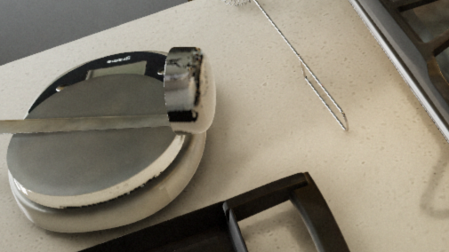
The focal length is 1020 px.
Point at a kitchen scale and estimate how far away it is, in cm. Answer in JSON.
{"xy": [148, 167], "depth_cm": 75.9}
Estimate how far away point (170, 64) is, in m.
0.740
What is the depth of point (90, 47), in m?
0.971
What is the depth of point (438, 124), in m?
0.788
